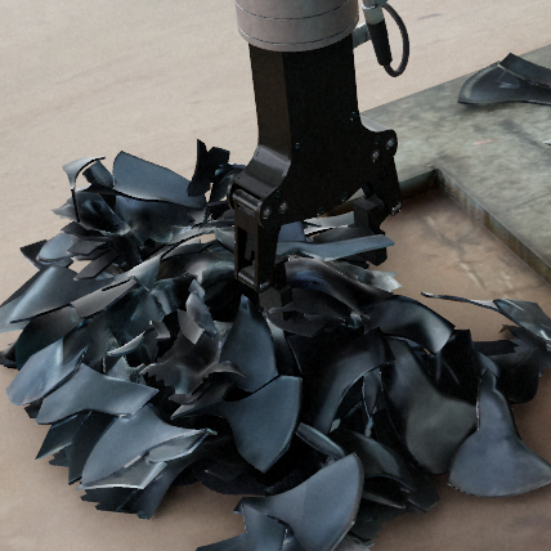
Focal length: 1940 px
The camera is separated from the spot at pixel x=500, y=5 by 55.9 inches.
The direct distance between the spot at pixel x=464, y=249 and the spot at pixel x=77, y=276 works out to 9.0 inches.
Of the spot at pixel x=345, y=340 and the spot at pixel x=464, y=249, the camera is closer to the spot at pixel x=345, y=340.
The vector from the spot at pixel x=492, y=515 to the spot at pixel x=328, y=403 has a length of 3.9 inches.
